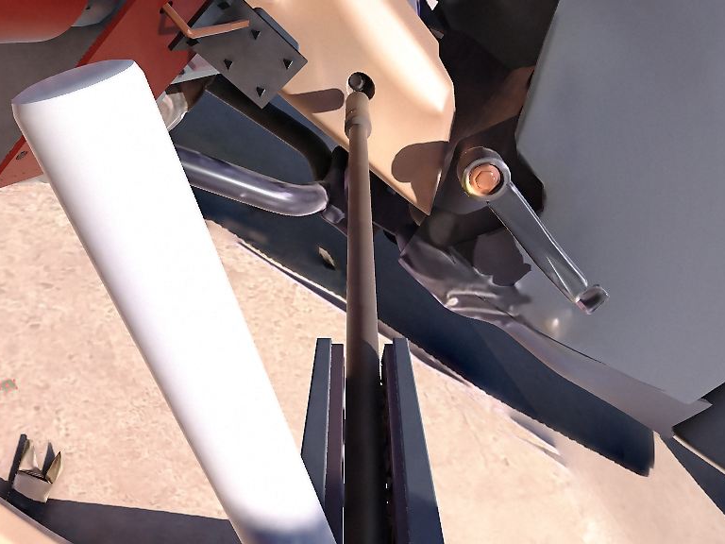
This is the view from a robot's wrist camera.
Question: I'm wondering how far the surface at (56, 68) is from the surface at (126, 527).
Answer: In the real scene, the surface at (126, 527) and the surface at (56, 68) are separated by 12.7 inches, point to point.

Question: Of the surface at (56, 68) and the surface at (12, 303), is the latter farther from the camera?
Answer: Yes.

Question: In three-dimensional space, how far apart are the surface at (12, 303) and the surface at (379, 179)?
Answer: The distance separating the surface at (12, 303) and the surface at (379, 179) is roughly 11.3 inches.

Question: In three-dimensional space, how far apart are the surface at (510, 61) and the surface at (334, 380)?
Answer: The segment joining the surface at (510, 61) and the surface at (334, 380) has a length of 12.5 inches.

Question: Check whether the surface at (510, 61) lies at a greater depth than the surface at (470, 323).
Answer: No.

